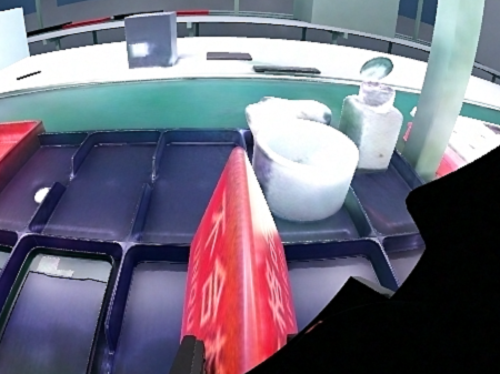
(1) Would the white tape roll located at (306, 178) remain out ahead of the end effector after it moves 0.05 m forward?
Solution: yes
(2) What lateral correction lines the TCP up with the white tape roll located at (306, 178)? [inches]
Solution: Something like 2.3 in to the right.
